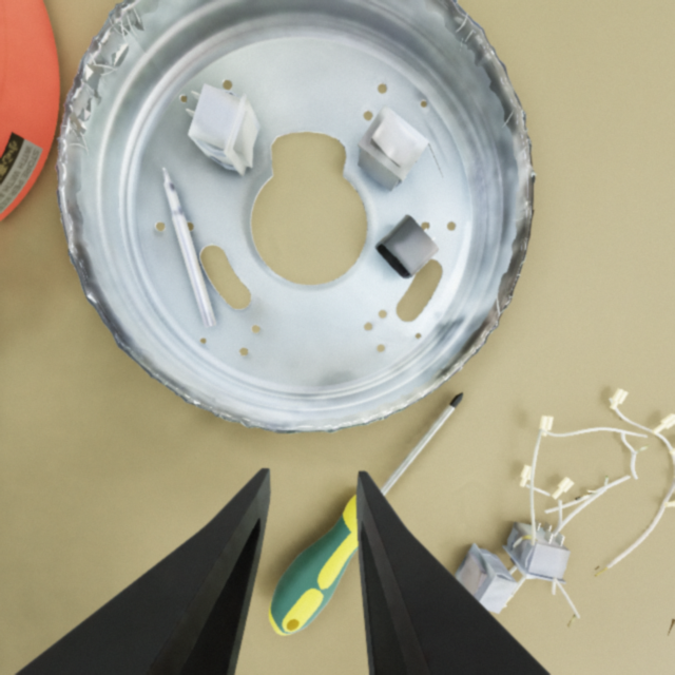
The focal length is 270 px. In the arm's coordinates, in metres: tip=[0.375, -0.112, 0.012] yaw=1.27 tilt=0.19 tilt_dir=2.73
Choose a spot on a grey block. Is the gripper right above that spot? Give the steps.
Grey block: pixel (386, 151)
Going straight down, the gripper lands at: (317, 407)
Error right in the picture: about 0.030 m
Error up in the picture: about 0.145 m
Picture right, in the arm's axes = (cos(yaw), sin(yaw)) = (cos(1.27), sin(1.27)) = (0.296, 0.955)
Picture up, in the arm's axes = (-sin(yaw), cos(yaw)) = (-0.955, 0.296)
Move = error right * picture right + error up * picture up = 0.030 * (0.296, 0.955) + 0.145 * (-0.955, 0.296) = (-0.130, 0.072) m
Target = tip + move = (0.375, -0.112) + (-0.130, 0.072) = (0.245, -0.040) m
Distance to move = sqrt((-0.130)^2 + 0.072^2) = 0.149 m
Lined up (within 0.02 m)? 0.149 >= 0.02, so no
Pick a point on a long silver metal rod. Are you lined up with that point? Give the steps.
Long silver metal rod: pixel (188, 247)
Going straight down, the gripper lands at: (317, 407)
Error right in the picture: about -0.081 m
Error up in the picture: about 0.094 m
Picture right, in the arm's axes = (cos(yaw), sin(yaw)) = (cos(1.27), sin(1.27)) = (0.296, 0.955)
Picture up, in the arm's axes = (-sin(yaw), cos(yaw)) = (-0.955, 0.296)
Move = error right * picture right + error up * picture up = -0.081 * (0.296, 0.955) + 0.094 * (-0.955, 0.296) = (-0.114, -0.050) m
Target = tip + move = (0.375, -0.112) + (-0.114, -0.050) = (0.261, -0.162) m
Distance to move = sqrt((-0.114)^2 + (-0.050)^2) = 0.124 m
Lined up (within 0.02 m)? 0.124 >= 0.02, so no
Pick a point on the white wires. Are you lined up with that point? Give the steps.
White wires: pixel (544, 423)
Going straight down, the gripper lands at: (317, 407)
Error right in the picture: about 0.151 m
Error up in the picture: about -0.007 m
Picture right, in the arm's axes = (cos(yaw), sin(yaw)) = (cos(1.27), sin(1.27)) = (0.296, 0.955)
Picture up, in the arm's axes = (-sin(yaw), cos(yaw)) = (-0.955, 0.296)
Move = error right * picture right + error up * picture up = 0.151 * (0.296, 0.955) + (-0.007) * (-0.955, 0.296) = (0.051, 0.142) m
Target = tip + move = (0.375, -0.112) + (0.051, 0.142) = (0.426, 0.030) m
Distance to move = sqrt(0.051^2 + 0.142^2) = 0.151 m
Lined up (within 0.02 m)? 0.151 >= 0.02, so no
